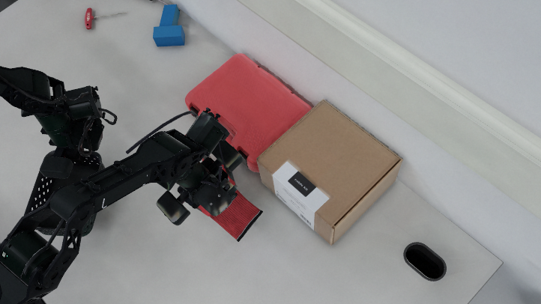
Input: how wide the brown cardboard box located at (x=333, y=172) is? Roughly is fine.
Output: ~26 cm
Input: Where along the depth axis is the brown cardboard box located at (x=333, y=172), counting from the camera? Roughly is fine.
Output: ~107 cm
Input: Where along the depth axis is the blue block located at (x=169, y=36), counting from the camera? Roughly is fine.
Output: ~136 cm
